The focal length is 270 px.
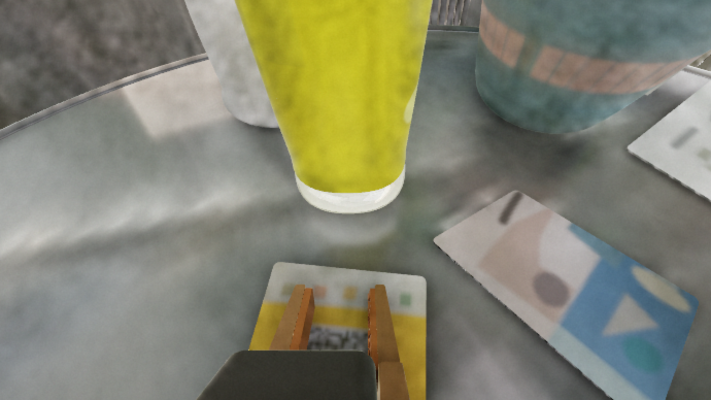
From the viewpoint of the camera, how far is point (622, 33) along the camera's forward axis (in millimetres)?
115

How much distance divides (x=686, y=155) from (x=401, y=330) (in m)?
0.218

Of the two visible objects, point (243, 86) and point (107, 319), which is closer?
point (107, 319)

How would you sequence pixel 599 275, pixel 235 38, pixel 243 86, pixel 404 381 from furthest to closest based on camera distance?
pixel 243 86 → pixel 235 38 → pixel 599 275 → pixel 404 381

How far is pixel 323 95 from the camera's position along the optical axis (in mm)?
88

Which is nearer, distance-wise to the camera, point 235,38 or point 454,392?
point 454,392

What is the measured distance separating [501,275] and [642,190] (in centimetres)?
11.4

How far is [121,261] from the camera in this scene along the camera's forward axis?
150 millimetres

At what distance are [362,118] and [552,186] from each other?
14.0 centimetres

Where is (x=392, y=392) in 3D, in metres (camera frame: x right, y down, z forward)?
(0.010, 0.052, 0.073)

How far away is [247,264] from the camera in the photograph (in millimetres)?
146

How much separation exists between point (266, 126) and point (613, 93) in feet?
0.684

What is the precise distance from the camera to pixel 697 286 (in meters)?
0.130

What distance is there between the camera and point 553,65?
0.462 feet

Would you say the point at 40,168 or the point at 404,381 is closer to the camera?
the point at 404,381

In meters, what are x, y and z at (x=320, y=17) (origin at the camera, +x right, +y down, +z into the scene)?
(-0.008, -0.045, 0.069)

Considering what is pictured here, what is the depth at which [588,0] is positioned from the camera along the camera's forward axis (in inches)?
4.36

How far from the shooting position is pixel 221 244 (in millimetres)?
153

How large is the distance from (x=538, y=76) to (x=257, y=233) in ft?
0.590

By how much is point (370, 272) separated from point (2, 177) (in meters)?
0.243

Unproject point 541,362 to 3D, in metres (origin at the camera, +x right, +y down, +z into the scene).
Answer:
(0.082, 0.071, 0.116)

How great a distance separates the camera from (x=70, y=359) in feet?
0.413

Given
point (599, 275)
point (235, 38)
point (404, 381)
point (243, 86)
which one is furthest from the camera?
point (243, 86)
